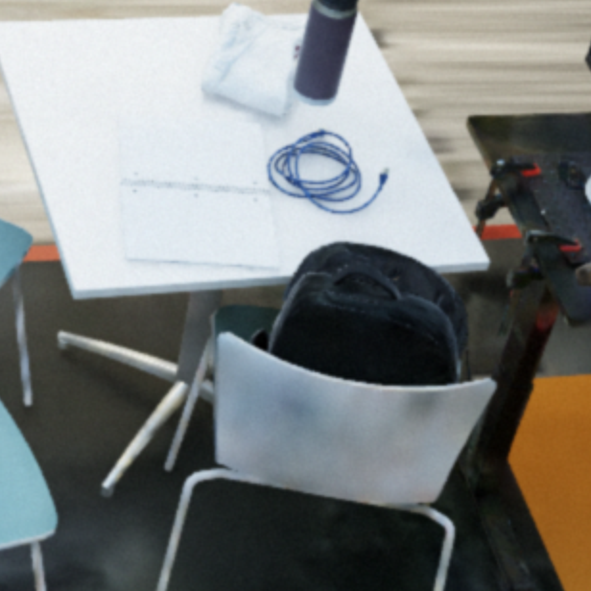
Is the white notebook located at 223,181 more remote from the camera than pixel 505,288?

No.

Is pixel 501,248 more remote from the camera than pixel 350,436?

Yes.

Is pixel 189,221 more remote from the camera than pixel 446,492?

No.

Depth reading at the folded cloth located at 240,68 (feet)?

Depth: 13.5 feet.

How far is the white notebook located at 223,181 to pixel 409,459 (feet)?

Roughly 2.1 feet.

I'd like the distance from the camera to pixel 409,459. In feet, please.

Roughly 12.1 feet from the viewpoint.

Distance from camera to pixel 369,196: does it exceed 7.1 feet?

Yes.

